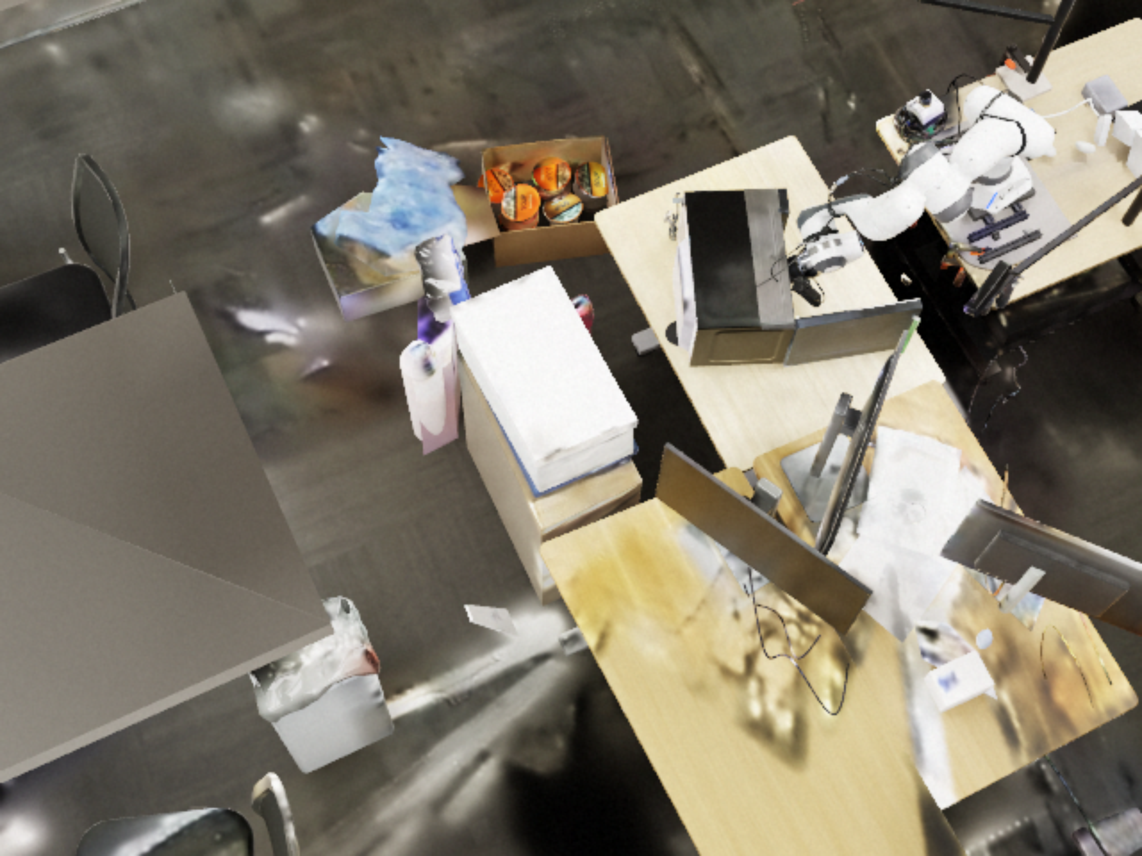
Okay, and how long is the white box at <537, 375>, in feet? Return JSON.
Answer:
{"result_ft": 1.7}
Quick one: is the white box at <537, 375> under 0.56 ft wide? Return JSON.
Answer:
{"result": false}
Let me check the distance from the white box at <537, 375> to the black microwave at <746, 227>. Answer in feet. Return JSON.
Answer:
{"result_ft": 2.5}
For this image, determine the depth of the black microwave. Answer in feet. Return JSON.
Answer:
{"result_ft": 14.9}
